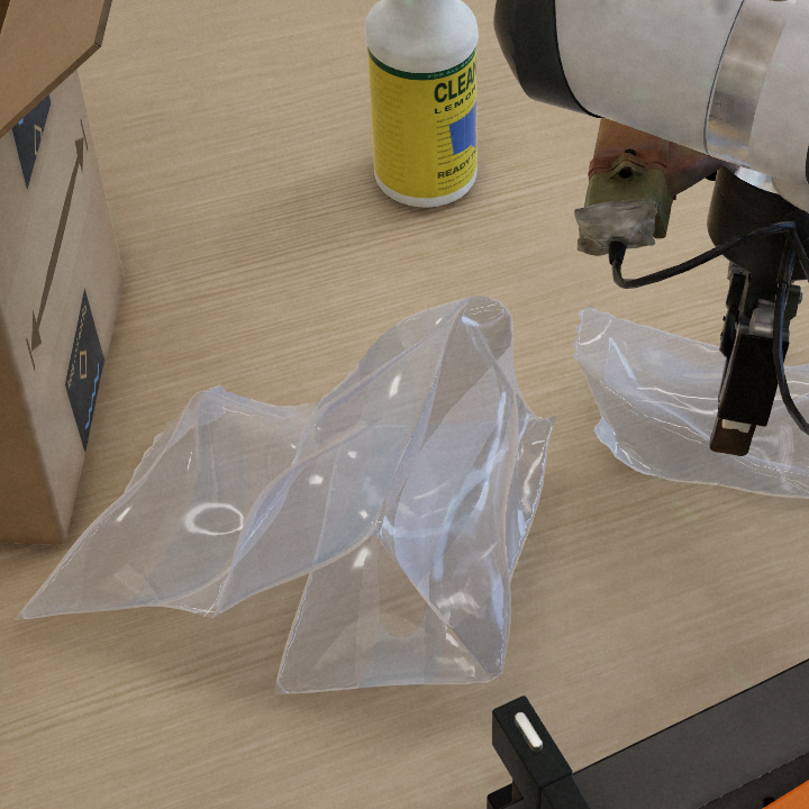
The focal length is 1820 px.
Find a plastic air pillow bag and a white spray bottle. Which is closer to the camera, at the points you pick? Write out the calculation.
Plastic air pillow bag: at (389, 456), depth ≈ 88.1 cm
White spray bottle: at (409, 100), depth ≈ 110.5 cm
Compare the depths: 88.1 < 110.5
Answer: plastic air pillow bag
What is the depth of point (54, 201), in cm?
95.2
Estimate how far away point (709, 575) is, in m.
1.00
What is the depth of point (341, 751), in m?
0.92
